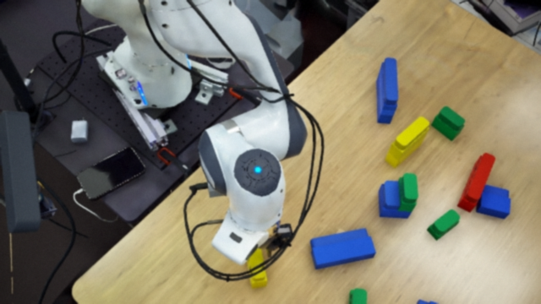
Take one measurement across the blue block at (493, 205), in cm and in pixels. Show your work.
Real span ≈ 6.5 cm
Endpoints: (491, 216), (498, 187)
Span in the image = √((498 − 491)² + (216 − 187)²) = 30 px
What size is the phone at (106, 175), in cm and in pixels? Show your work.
Real span ≈ 14.6 cm
Endpoints: (82, 189), (139, 157)
Span in the image = √((139 − 82)² + (189 − 157)²) = 65 px
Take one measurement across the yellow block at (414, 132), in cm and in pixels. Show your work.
Real span ≈ 11.0 cm
Endpoints: (391, 154), (428, 121)
Span in the image = √((428 − 391)² + (154 − 121)²) = 50 px
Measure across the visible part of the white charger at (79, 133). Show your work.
Real span ≈ 5.3 cm
Endpoints: (79, 120), (79, 142)
Span in the image = 142 − 120 = 22 px
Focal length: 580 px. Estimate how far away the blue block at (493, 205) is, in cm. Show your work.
Depth = focal length × real span / span in the image = 580 × 6.5 / 30 = 125.7 cm
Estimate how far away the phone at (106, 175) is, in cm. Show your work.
Depth = focal length × real span / span in the image = 580 × 14.6 / 65 = 130.3 cm
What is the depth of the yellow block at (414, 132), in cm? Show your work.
Depth = focal length × real span / span in the image = 580 × 11.0 / 50 = 127.6 cm
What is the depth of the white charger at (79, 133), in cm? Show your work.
Depth = focal length × real span / span in the image = 580 × 5.3 / 22 = 139.7 cm
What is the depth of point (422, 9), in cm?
157.9
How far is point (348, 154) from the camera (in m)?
1.345
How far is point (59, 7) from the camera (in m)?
1.599
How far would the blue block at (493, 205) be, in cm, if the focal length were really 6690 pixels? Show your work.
Depth = focal length × real span / span in the image = 6690 × 6.5 / 30 = 1449.5 cm
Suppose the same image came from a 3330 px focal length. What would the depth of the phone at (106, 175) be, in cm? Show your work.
Depth = focal length × real span / span in the image = 3330 × 14.6 / 65 = 748.0 cm
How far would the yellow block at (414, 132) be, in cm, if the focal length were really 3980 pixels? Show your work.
Depth = focal length × real span / span in the image = 3980 × 11.0 / 50 = 875.6 cm
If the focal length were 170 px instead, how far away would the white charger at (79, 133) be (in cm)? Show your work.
Depth = focal length × real span / span in the image = 170 × 5.3 / 22 = 41.0 cm
